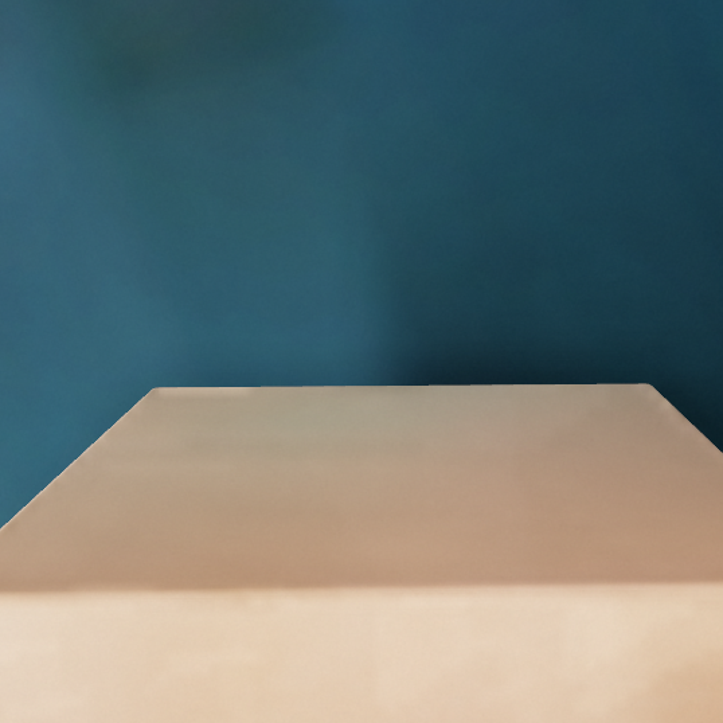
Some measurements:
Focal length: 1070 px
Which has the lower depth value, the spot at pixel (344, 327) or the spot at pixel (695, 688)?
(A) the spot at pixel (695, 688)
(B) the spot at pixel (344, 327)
(A) the spot at pixel (695, 688)

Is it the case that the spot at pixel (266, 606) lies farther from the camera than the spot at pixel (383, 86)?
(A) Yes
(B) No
(B) No

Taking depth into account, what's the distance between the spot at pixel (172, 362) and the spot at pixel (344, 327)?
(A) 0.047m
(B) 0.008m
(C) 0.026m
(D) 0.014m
(C) 0.026m

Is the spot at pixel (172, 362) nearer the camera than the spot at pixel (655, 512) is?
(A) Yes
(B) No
(B) No

